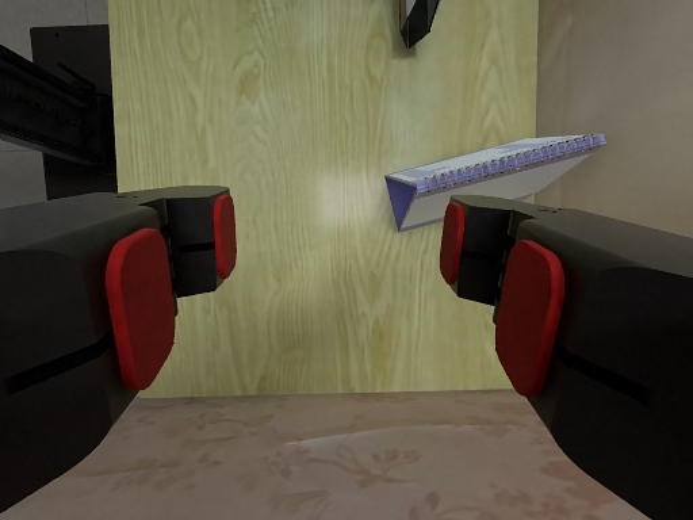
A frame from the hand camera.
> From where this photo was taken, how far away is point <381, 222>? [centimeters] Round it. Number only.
50
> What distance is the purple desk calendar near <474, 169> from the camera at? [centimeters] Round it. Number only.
34
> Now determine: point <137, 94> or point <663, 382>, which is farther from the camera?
point <137, 94>
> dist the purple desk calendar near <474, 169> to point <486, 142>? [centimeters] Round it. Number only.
19
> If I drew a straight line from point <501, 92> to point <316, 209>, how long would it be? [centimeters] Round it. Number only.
31
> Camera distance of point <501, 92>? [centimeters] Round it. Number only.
49
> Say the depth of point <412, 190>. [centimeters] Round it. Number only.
49
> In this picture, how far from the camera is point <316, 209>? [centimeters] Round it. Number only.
49
